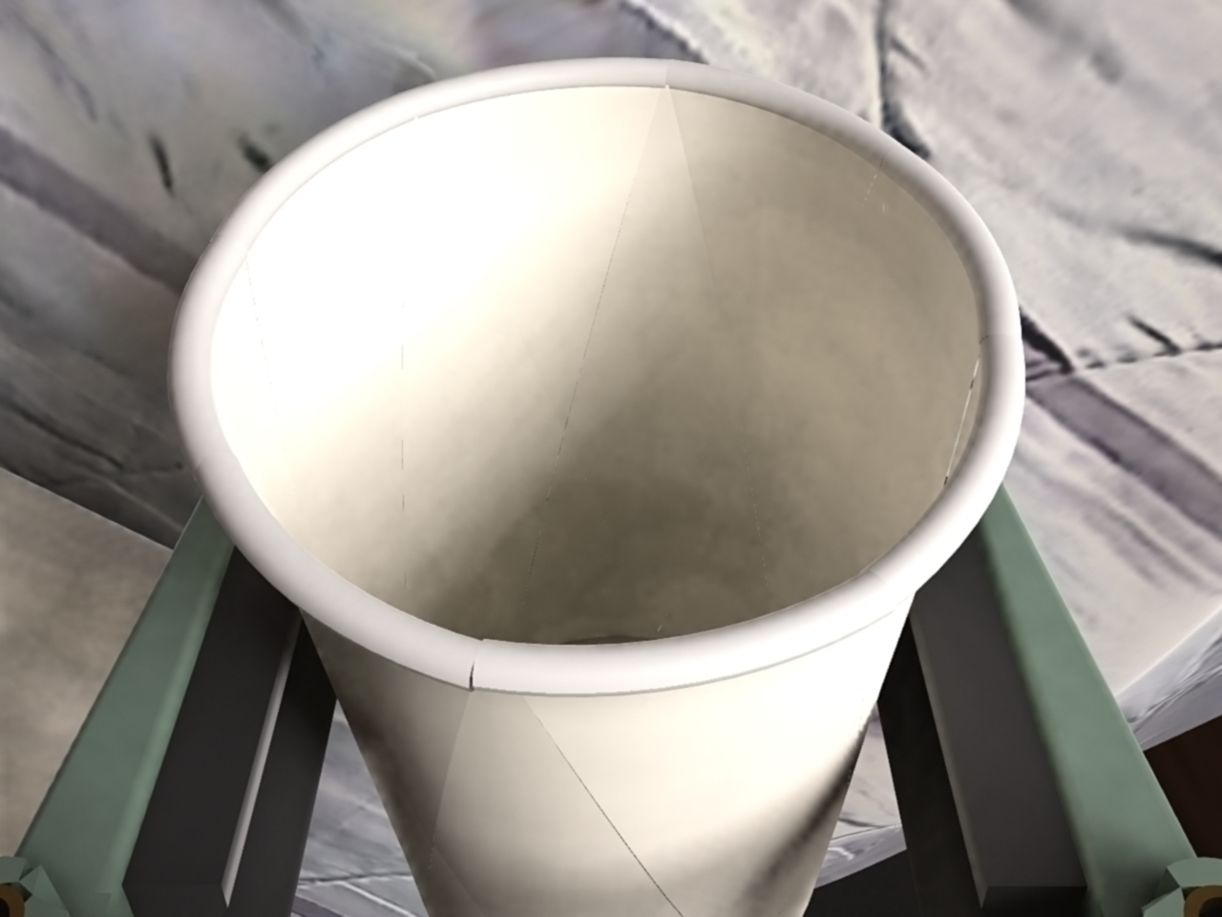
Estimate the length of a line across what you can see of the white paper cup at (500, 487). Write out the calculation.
Actual span ≈ 5.5 cm
Endpoints: (199, 487), (998, 487)
Apparent span = 998 - 199 = 799 px
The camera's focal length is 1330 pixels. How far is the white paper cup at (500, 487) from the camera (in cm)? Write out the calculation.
Distance from the camera = focal length × actual span / apparent span = 1330 × 5.5 / 799 = 9.2 cm
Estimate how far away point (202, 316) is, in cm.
10.5
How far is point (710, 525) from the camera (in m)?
0.166
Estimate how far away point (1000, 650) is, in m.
0.120
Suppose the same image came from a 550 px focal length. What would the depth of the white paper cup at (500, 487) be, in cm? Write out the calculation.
Distance from the camera = focal length × actual span / apparent span = 550 × 5.5 / 799 = 3.8 cm
